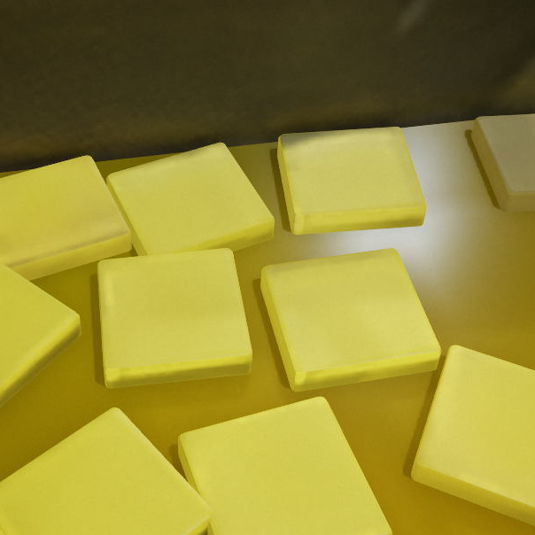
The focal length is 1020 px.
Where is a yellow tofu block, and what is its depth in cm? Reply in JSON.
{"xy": [271, 531], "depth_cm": 30.3}
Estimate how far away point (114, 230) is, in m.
0.396
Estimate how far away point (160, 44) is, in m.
0.403
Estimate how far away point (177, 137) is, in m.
0.437
